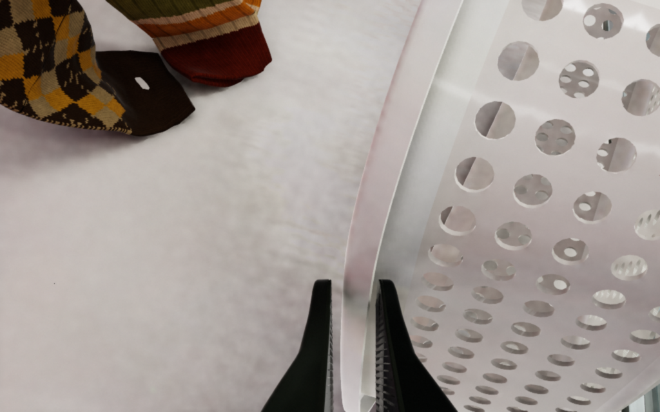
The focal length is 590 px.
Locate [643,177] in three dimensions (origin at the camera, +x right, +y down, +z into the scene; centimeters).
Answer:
(6.3, -0.6, 11.7)

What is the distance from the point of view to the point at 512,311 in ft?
0.478

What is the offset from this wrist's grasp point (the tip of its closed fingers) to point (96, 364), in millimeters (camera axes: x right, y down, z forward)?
(-121, 46, 134)

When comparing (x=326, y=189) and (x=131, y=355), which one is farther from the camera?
(x=326, y=189)

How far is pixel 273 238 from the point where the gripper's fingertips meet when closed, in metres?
0.191

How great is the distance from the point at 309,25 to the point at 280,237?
0.585 feet

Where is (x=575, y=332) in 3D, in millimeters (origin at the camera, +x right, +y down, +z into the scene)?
(61, 31, 145)

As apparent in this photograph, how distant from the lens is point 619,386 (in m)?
0.160

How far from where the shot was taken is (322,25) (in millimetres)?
436

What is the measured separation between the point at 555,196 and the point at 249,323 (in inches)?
8.66

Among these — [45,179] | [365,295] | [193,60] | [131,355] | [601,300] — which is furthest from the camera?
[193,60]

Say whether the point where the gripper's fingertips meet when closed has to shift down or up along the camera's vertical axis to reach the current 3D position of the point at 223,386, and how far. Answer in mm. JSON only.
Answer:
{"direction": "down", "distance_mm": 59}

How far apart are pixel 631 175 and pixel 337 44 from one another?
0.335 meters

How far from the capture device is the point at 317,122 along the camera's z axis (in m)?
0.389

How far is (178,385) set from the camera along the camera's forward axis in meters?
0.290

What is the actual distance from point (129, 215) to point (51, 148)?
65 millimetres

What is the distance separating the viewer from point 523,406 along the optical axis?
192 millimetres

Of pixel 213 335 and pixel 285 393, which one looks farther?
pixel 213 335

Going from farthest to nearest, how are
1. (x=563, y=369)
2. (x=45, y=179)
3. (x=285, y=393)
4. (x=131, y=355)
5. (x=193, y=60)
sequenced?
(x=193, y=60), (x=45, y=179), (x=131, y=355), (x=563, y=369), (x=285, y=393)

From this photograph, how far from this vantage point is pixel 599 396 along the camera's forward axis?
0.169 metres

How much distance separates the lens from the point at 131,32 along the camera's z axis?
1.308 ft

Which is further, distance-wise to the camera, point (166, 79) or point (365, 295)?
point (166, 79)

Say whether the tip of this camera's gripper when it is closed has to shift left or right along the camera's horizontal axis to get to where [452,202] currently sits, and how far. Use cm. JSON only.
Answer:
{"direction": "right", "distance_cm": 2.0}

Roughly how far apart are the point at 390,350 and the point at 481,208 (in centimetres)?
3.6

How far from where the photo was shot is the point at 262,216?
0.346 m

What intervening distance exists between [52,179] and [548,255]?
29.1cm

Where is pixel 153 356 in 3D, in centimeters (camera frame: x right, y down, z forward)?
(-8.9, 7.6, 29.5)
